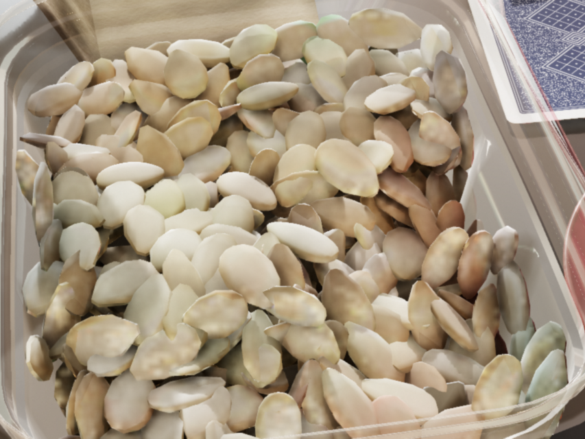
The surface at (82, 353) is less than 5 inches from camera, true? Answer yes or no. no
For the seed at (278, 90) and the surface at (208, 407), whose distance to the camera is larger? the seed at (278, 90)
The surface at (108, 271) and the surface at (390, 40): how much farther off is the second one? 3.0 inches
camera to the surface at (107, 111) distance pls 16.4 inches
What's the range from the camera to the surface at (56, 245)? 14.3 inches
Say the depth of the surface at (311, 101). 16.6 inches
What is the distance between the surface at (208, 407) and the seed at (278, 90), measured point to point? 4.5 inches
